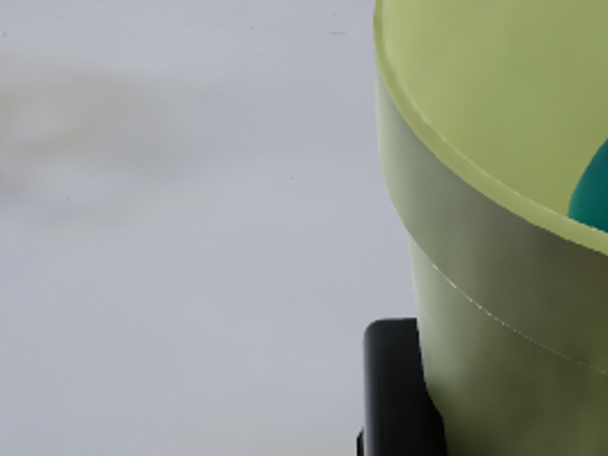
Q1. the depth at the spot at pixel [109, 14]?
A1. 28.2 centimetres.

Q2. Determine whether the spot at pixel [291, 201] or the spot at pixel [452, 28] is closer to the camera.
A2. The spot at pixel [452, 28].

Q3. Answer this for the image: the spot at pixel [187, 97] closer to the camera than the spot at pixel [383, 348]?
A3. No.

Q4. What's the depth of the spot at pixel [468, 413] in this frame?
A4. 13.3 centimetres.

Q5. Kindly provide the distance between the spot at pixel [383, 348] and the spot at pixel [291, 201].
A5. 9.1 centimetres.

Q6. Please verify whether the lens is less than 10 centimetres from the spot at pixel [70, 90].
A6. No.

